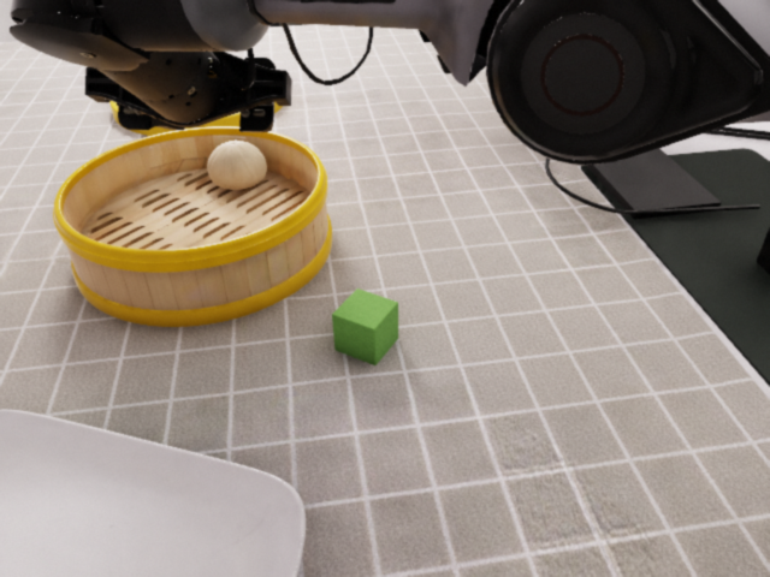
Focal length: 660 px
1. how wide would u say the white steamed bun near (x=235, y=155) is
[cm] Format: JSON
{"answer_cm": 5.3}
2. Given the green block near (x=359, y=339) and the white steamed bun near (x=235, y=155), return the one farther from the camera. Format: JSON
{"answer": "white steamed bun"}
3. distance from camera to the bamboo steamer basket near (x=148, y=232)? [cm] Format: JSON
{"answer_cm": 55.1}
